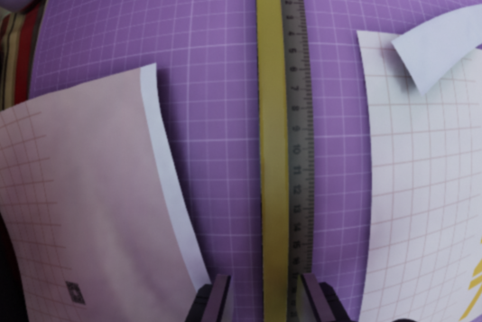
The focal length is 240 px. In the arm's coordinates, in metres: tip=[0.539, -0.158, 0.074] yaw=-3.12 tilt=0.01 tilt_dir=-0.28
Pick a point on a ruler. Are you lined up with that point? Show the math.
Ruler: at (279, 25)
Where the gripper would land: (265, 281)
Gap right in the picture: about 0.007 m
Gap up in the picture: about 0.127 m
Picture right, in the arm's axes = (cos(yaw), sin(yaw)) = (cos(-3.12), sin(-3.12)) = (-1.000, -0.022)
Picture up, in the arm's axes = (-sin(yaw), cos(yaw)) = (0.022, -1.000)
Move = gap right * picture right + gap up * picture up = 0.007 * (-1.000, -0.022) + 0.127 * (0.022, -1.000) = (-0.004, -0.127) m
Goal = tip + move = (0.539, -0.158) + (-0.004, -0.127) = (0.535, -0.285) m
Length of the move = sqrt((-0.004)^2 + (-0.127)^2) = 0.127 m
Lined up (within 0.02 m)? 0.127 >= 0.02, so no
